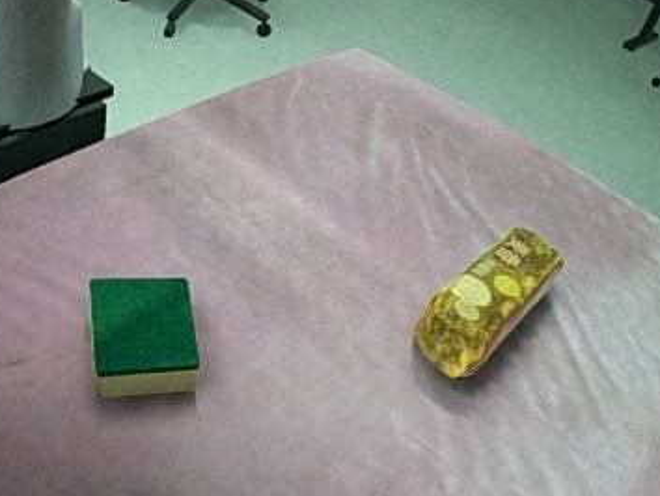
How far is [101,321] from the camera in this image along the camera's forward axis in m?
0.44

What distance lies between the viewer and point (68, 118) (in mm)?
657

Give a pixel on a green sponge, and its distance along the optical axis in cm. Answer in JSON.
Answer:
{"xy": [166, 358], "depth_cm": 43.2}

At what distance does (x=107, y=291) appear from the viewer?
0.46m

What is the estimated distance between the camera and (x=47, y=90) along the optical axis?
621 millimetres

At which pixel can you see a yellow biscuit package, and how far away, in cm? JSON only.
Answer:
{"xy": [448, 340], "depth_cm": 48.8}

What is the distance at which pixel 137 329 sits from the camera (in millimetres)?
445

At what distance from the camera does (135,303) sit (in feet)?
1.51
